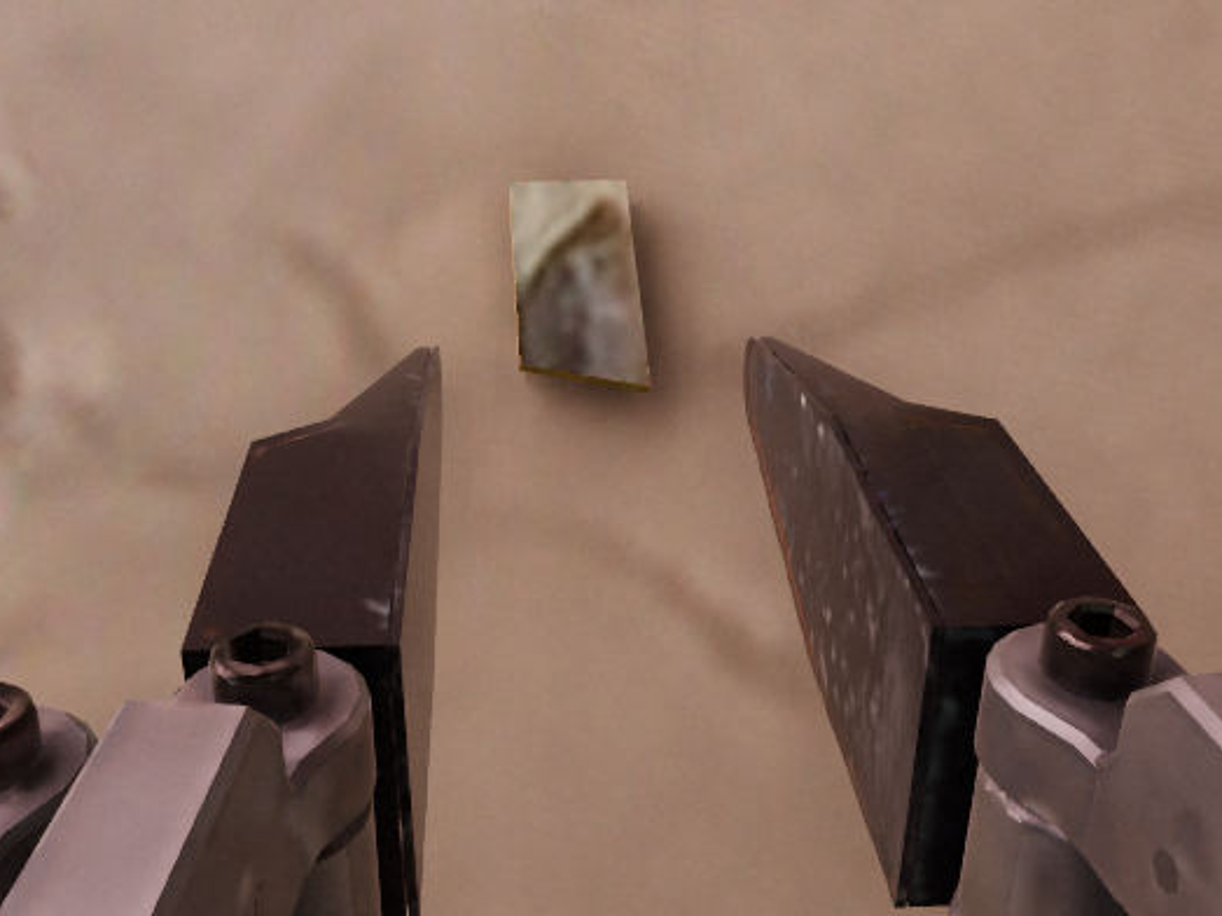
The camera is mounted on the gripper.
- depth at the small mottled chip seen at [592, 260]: 0.158 meters
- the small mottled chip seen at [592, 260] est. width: 0.014 meters
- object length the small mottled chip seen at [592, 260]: 0.023 meters
